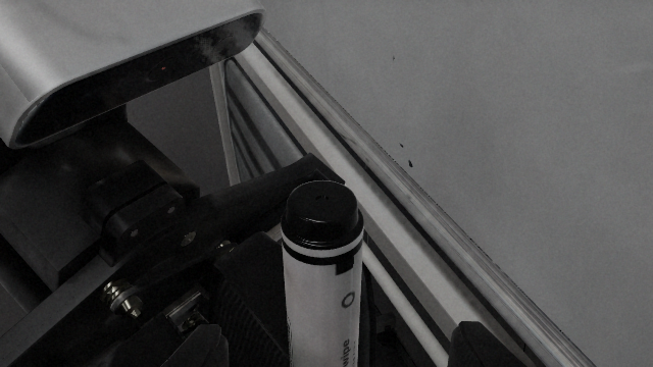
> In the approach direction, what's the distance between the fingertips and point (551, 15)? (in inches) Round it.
about 4 in
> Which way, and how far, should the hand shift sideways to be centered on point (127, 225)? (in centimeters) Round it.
5 cm to the left
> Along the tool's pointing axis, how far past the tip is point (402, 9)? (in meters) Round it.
about 0.19 m
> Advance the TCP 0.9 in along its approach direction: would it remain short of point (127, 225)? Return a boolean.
true
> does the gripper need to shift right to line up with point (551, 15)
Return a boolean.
true
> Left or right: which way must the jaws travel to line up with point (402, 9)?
right
